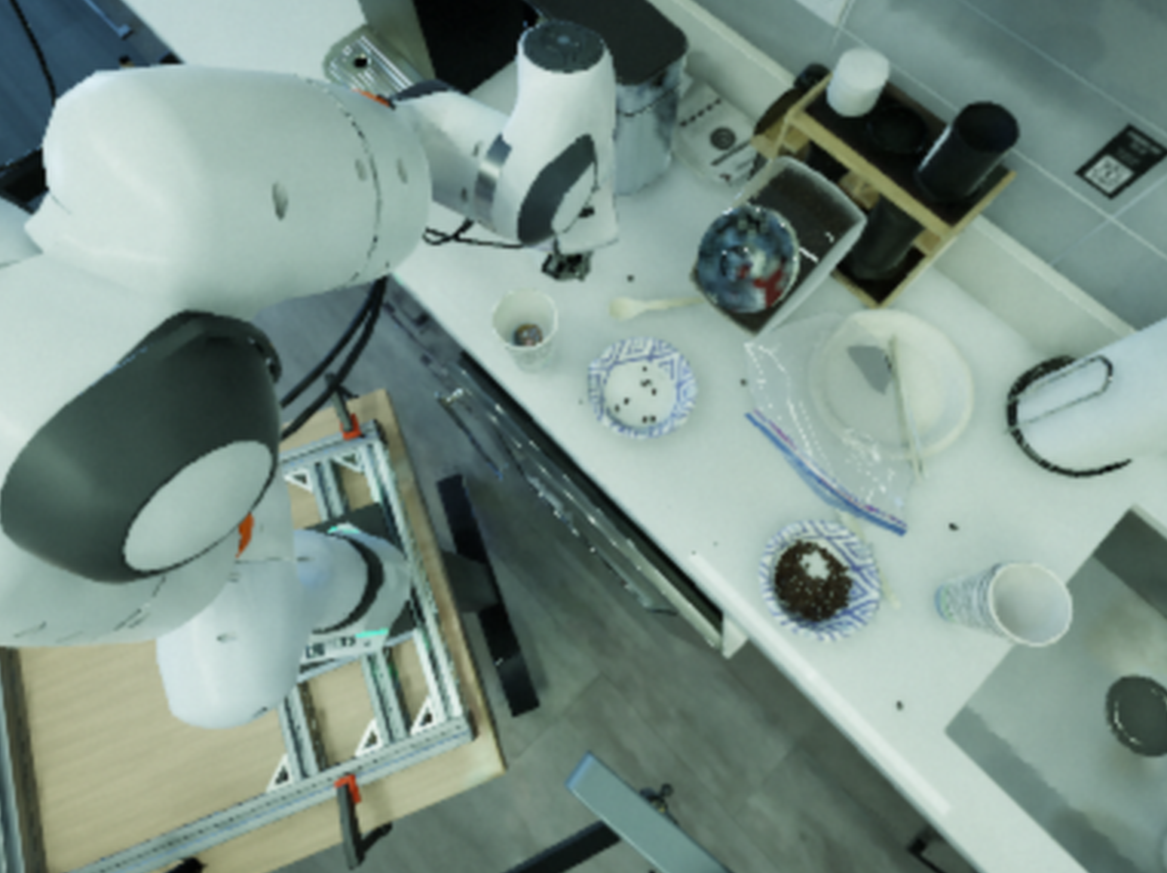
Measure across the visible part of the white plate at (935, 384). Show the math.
Real size ≈ 20.5 cm
Opposite edges: (894, 310), (949, 443)
Size in pixels = √((949 − 894)² + (443 − 310)²) = 144 px
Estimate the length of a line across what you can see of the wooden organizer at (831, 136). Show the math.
Real size ≈ 25.8 cm
Opposite edges: (799, 101), (946, 247)
Size in pixels = √((946 − 799)² + (247 − 101)²) = 207 px
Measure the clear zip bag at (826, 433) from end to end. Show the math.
Real size ≈ 26.5 cm
Opposite edges: (802, 318), (843, 511)
Size in pixels = √((843 − 802)² + (511 − 318)²) = 197 px
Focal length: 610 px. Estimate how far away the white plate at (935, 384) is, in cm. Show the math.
Distance from the camera = focal length × real size / size in pixels = 610 × 20.5 / 144 = 86.8 cm
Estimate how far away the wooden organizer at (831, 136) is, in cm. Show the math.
Distance from the camera = focal length × real size / size in pixels = 610 × 25.8 / 207 = 76.0 cm
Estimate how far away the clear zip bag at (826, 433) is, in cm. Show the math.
Distance from the camera = focal length × real size / size in pixels = 610 × 26.5 / 197 = 82.1 cm
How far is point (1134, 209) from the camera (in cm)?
68.2
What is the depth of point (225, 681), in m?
0.480
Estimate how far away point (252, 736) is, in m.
0.862
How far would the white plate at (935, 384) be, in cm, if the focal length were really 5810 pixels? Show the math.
Distance from the camera = focal length × real size / size in pixels = 5810 × 20.5 / 144 = 827.1 cm
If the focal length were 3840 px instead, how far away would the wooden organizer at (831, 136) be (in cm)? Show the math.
Distance from the camera = focal length × real size / size in pixels = 3840 × 25.8 / 207 = 478.6 cm
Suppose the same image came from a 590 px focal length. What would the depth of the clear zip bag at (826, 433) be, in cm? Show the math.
Distance from the camera = focal length × real size / size in pixels = 590 × 26.5 / 197 = 79.4 cm
